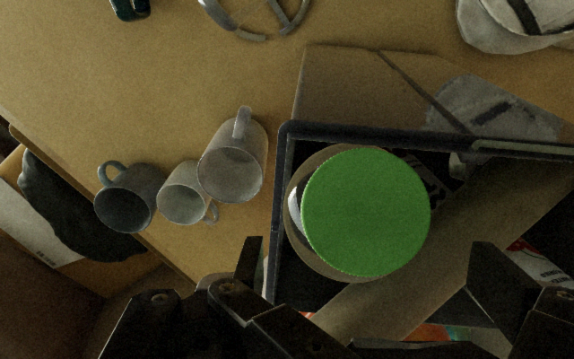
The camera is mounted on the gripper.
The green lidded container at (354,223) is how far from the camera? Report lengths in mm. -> 168 mm
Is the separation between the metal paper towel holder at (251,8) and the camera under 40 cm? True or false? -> true
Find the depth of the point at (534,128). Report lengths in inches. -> 9.8 in
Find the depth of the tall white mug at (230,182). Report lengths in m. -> 0.551 m
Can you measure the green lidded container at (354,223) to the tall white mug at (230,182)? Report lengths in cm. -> 40.0 cm
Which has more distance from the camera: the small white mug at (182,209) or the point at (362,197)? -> the small white mug at (182,209)
